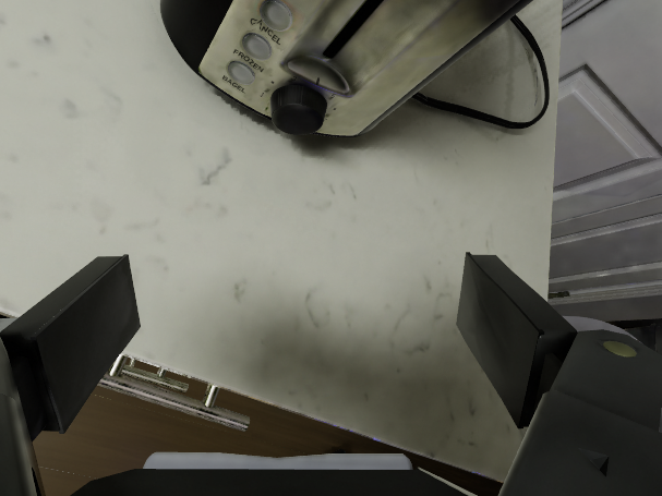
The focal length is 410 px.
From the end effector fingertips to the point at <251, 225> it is 0.114 metres.
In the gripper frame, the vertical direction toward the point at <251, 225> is down.
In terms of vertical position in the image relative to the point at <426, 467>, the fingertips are further up.
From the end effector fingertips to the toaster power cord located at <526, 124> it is 0.337 metres.
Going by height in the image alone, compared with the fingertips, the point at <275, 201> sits higher.
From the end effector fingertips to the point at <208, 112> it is 0.148 metres.
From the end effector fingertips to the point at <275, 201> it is 0.125 metres.
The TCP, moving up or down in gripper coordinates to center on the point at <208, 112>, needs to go 0.038 metres up.
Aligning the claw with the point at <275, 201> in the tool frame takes 0.018 metres left and 0.012 metres down.
